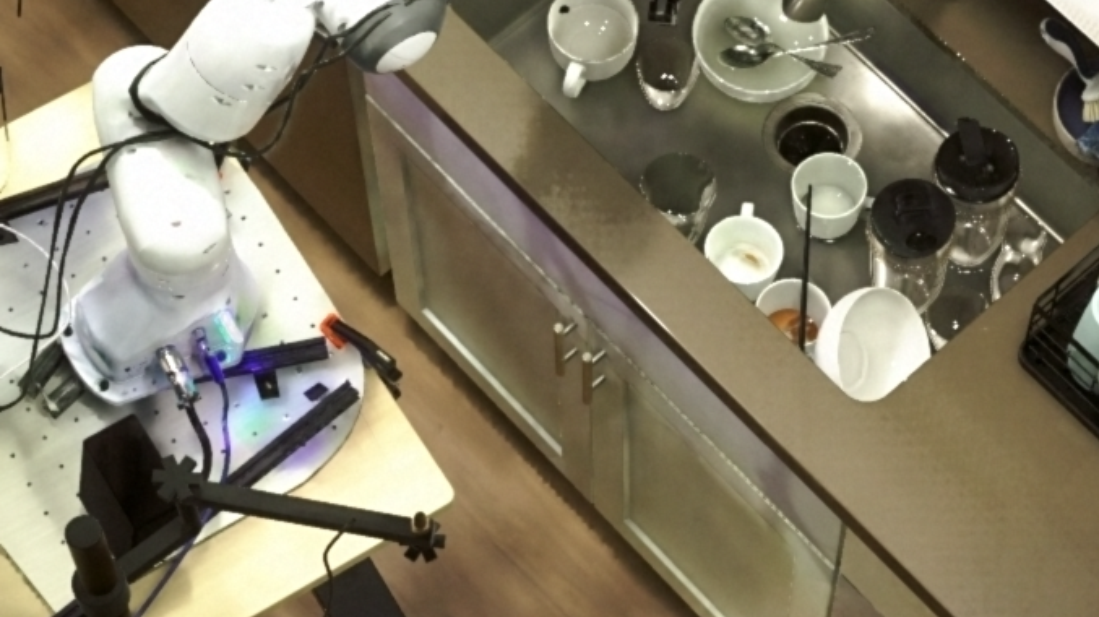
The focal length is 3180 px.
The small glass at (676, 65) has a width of 0.08 m.
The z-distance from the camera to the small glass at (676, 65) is 3.86 m.
